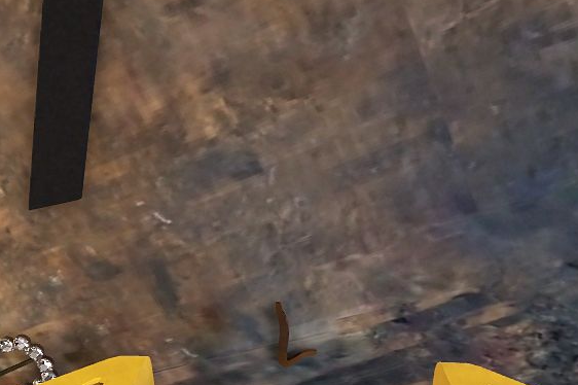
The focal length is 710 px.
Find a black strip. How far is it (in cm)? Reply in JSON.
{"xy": [69, 15], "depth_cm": 19.1}
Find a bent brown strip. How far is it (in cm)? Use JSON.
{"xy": [282, 316], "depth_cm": 22.7}
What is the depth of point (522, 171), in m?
0.20
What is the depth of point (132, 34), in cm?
19.4
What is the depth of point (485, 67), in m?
0.19
